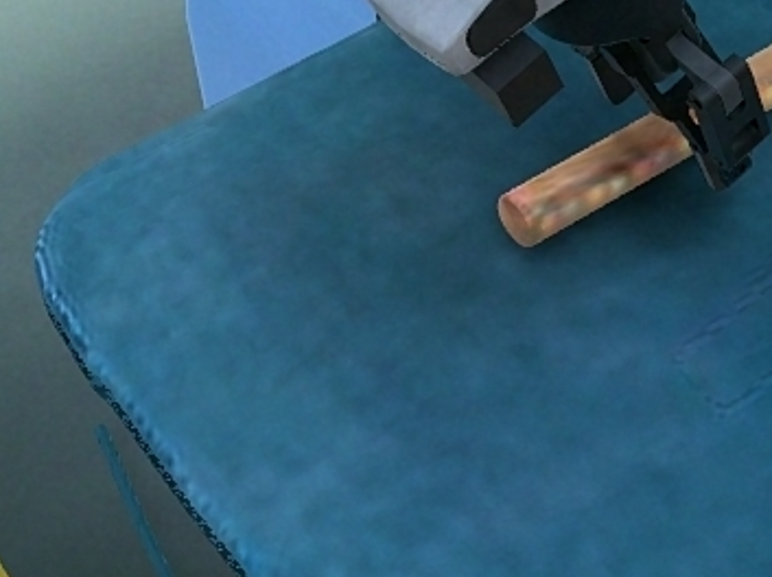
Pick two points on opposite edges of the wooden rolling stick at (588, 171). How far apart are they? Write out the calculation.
Actual size ≈ 2.6 cm
Opposite edges: (578, 153), (607, 203)
Size in pixels = sqrt((607 - 578)^2 + (203 - 153)^2) = 58 px
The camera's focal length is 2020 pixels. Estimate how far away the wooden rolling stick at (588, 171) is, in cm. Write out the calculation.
Distance from the camera = focal length * actual size / size in pixels = 2020 * 2.6 / 58 = 90.6 cm
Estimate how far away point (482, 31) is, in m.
0.751
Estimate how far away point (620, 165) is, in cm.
90.1
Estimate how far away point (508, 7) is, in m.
0.753
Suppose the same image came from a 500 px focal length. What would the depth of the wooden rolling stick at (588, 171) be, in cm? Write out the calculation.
Distance from the camera = focal length * actual size / size in pixels = 500 * 2.6 / 58 = 22.4 cm
